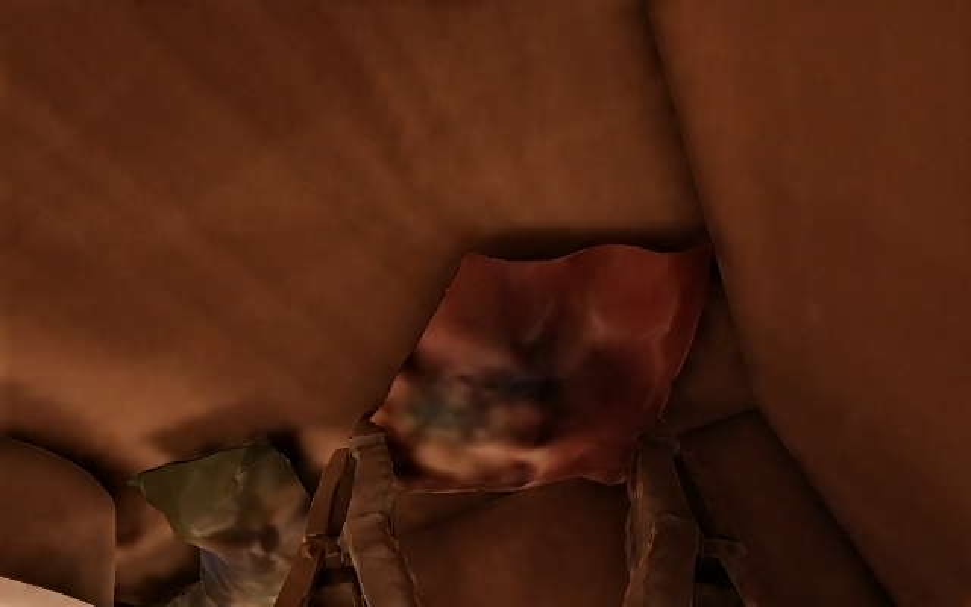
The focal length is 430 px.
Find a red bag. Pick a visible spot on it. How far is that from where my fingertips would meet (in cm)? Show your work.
Where the fingertips would meet: at (509, 427), depth ≈ 14.9 cm
Red bag: at (584, 331), depth ≈ 10.5 cm
Forward = object depth − fingertip depth = 10.5 − 14.9 = -4.4 cm
Right of the fingertips ≈ 1.6 cm
Down from the fingertips ≈ -3.6 cm
Straight-line distance = √(forward² + right² + down²) = √((-4.4)² + 1.6² + (-3.6)²) = 5.9 cm
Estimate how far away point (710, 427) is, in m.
0.164
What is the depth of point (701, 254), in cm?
10.4
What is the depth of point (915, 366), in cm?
5.2
